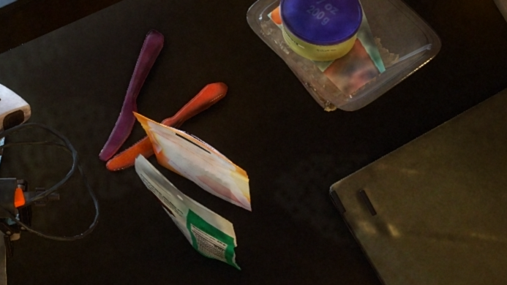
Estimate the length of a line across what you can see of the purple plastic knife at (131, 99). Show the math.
Real size ≈ 17.1 cm
Edge pixels: (109, 158), (158, 33)
Apparent size = √((158 - 109)² + (158 - 33)²) = 134 px
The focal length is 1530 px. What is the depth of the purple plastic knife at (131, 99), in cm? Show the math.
Depth = focal length · real size / apparent size = 1530 · 17.1 / 134 = 195.2 cm
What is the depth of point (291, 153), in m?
1.867
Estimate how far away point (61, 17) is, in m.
2.727
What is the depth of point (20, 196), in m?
1.622
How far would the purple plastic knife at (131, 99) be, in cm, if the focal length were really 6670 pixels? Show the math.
Depth = focal length · real size / apparent size = 6670 · 17.1 / 134 = 851.2 cm
